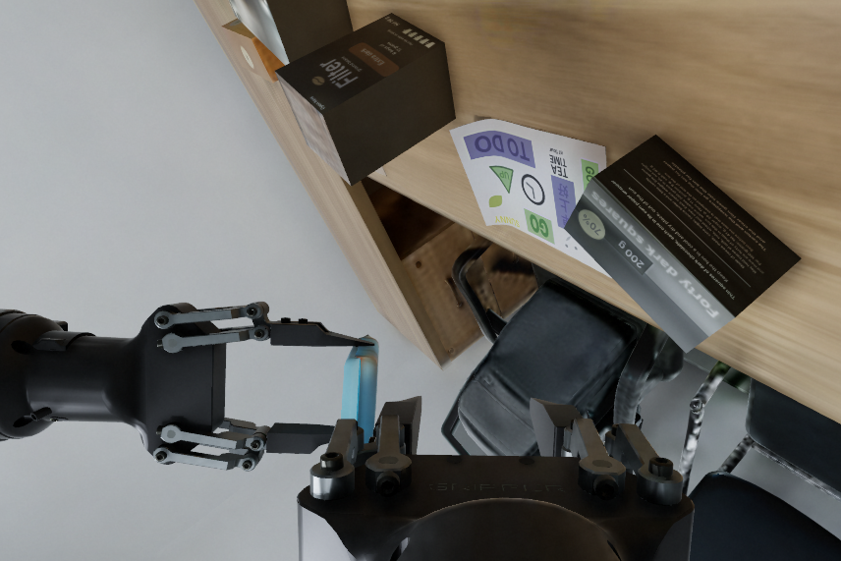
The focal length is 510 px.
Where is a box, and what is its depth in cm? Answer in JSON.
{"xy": [699, 262], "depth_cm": 32.6}
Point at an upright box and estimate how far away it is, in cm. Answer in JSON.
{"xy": [364, 118], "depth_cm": 49.8}
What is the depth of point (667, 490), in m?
0.115
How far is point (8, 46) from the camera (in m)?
1.077
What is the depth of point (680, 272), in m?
0.328
